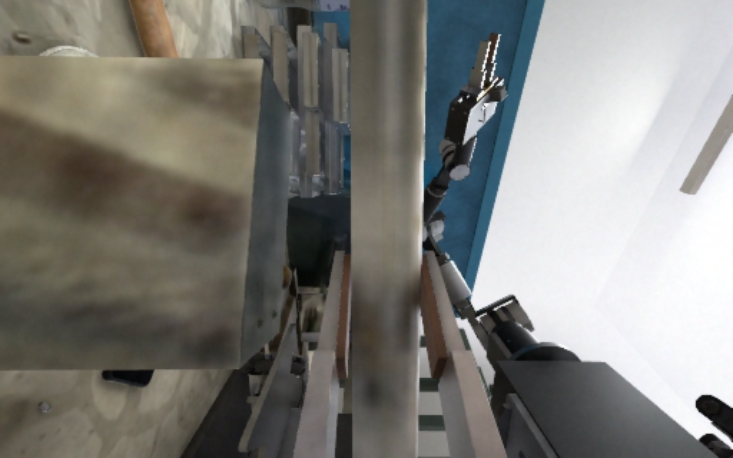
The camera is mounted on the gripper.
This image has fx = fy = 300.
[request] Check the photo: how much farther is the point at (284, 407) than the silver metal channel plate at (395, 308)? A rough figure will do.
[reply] About 0.41 m.
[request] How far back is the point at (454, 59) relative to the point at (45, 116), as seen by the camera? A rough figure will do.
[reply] Just about 0.78 m.
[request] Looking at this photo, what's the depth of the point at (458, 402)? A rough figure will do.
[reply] Roughly 0.08 m from the viewpoint.
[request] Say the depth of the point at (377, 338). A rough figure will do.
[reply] Its depth is about 0.13 m.
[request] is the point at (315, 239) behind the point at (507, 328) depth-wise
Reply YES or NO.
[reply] YES
